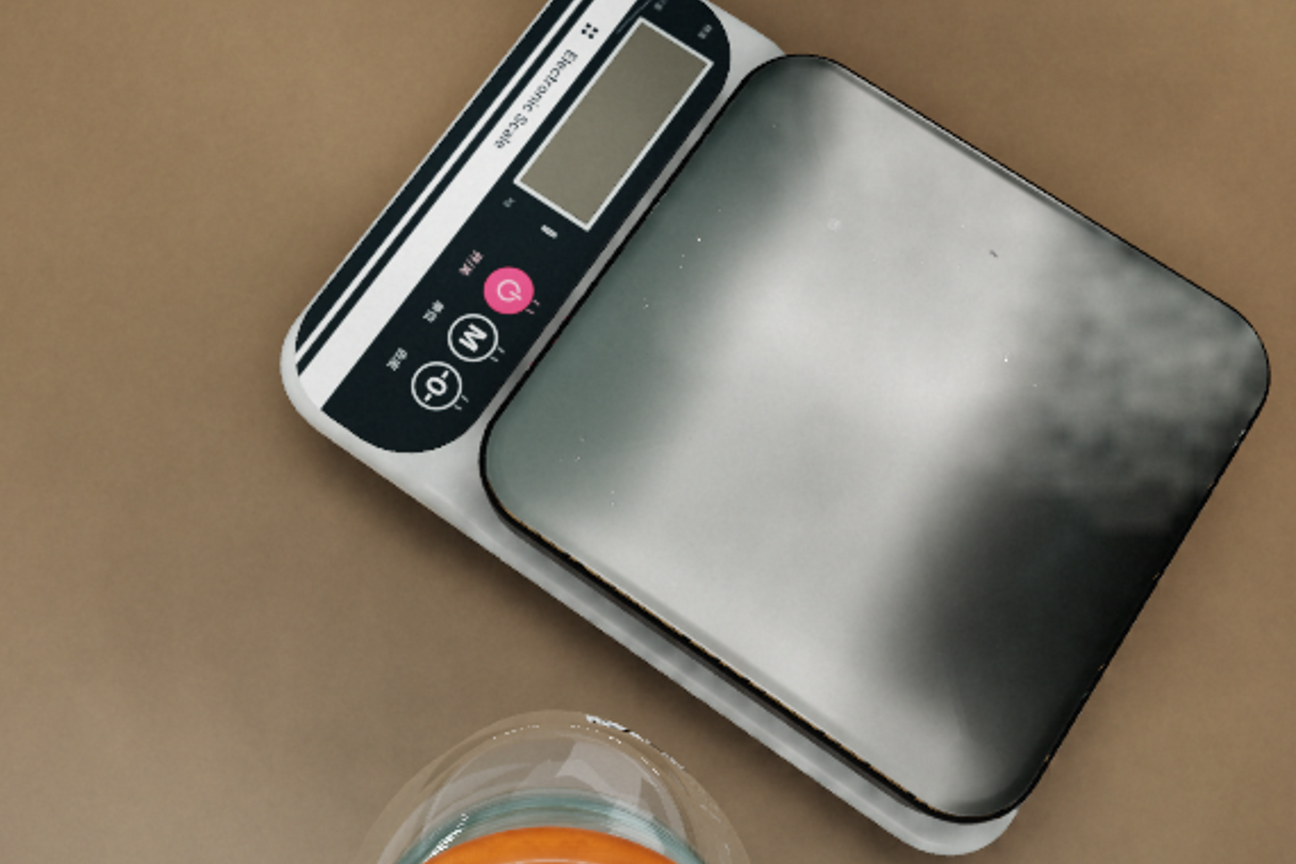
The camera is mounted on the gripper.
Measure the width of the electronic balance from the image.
19.3 cm
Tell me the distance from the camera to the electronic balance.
21.4 cm
